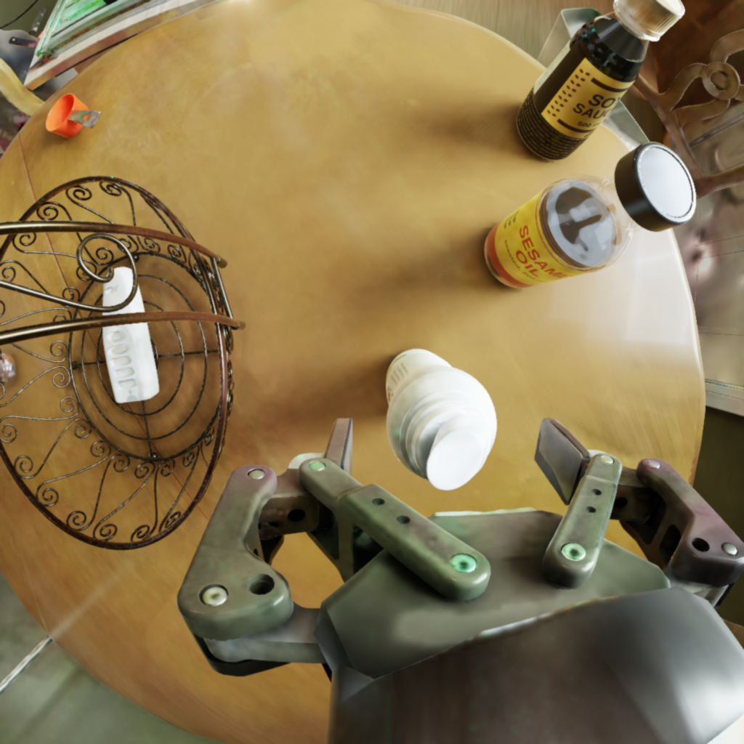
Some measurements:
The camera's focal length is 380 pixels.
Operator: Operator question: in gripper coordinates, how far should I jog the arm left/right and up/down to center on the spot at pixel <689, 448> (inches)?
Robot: Right 13.3 in; down 4.3 in.
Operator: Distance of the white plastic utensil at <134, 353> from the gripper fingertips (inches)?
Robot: 11.2 in.
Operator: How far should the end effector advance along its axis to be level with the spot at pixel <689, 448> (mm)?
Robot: 142 mm.
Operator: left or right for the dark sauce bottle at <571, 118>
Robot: Right.
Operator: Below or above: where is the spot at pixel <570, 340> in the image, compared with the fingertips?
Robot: Above.
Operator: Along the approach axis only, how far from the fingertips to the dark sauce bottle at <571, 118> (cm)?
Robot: 11.8 cm.
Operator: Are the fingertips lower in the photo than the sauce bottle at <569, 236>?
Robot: Yes.
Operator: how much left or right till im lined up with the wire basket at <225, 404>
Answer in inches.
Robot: Left 4.9 in.
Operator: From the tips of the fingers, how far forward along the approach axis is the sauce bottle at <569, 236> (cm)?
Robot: 3.8 cm.
